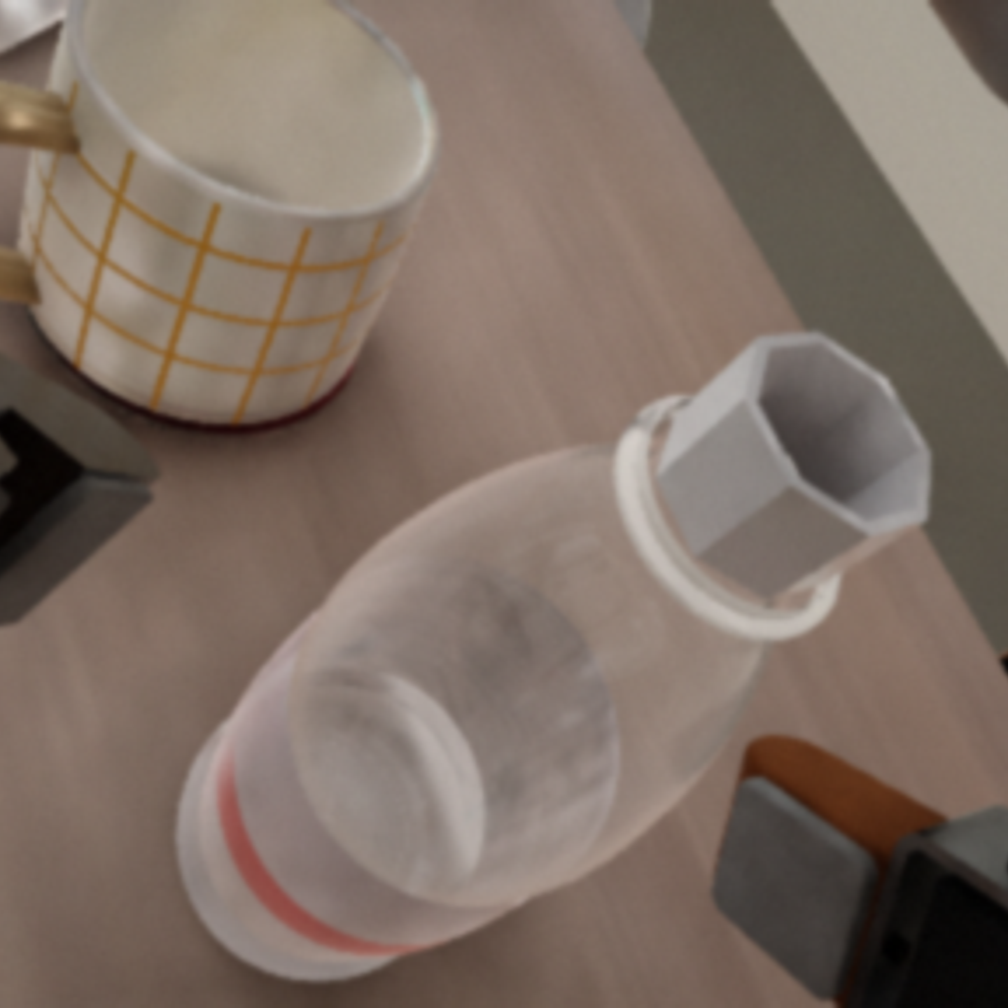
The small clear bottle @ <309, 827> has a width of 1.9 inches.
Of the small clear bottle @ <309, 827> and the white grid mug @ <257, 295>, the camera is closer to the small clear bottle.
